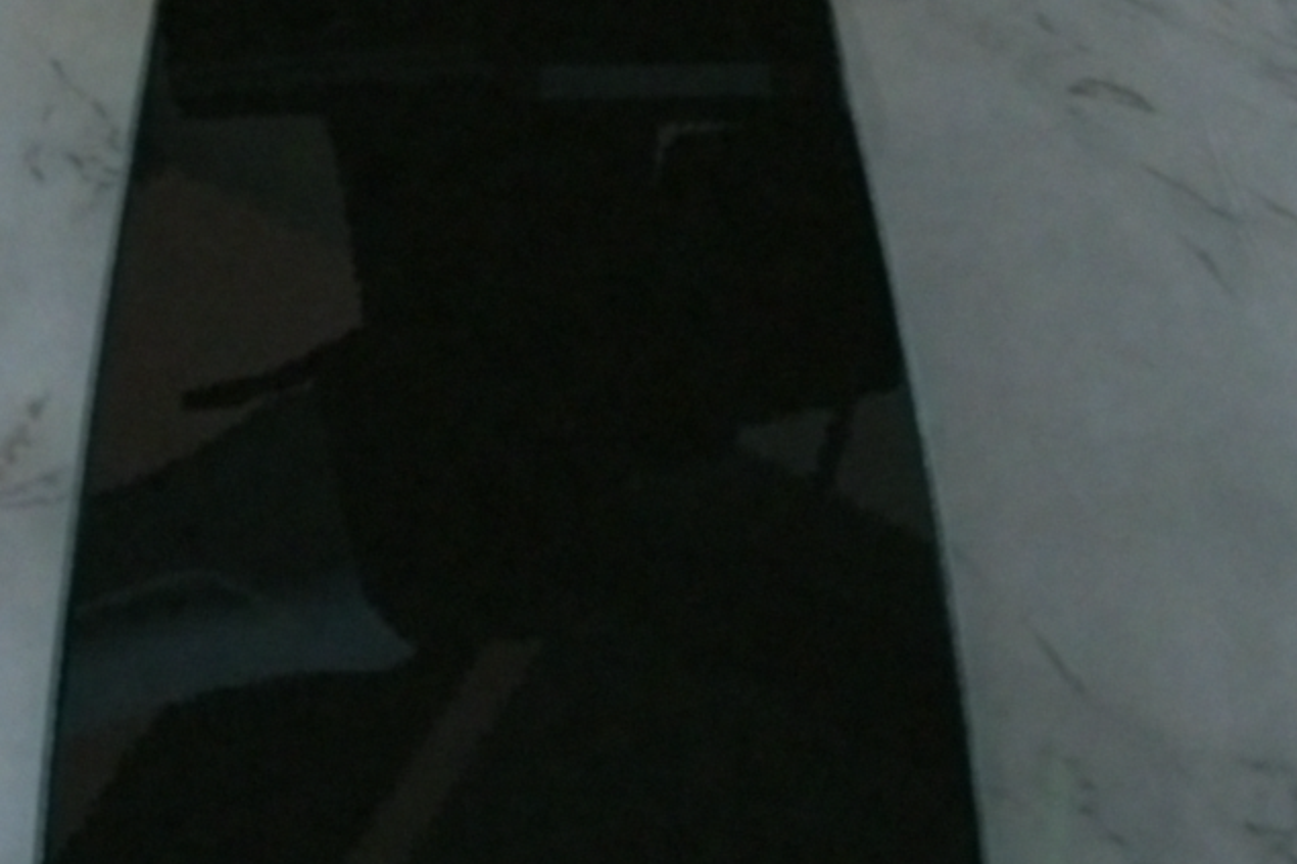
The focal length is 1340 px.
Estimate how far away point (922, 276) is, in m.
0.173
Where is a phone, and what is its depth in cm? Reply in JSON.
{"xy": [448, 462], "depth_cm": 10.7}
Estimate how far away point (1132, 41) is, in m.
0.195
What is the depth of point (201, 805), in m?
0.094
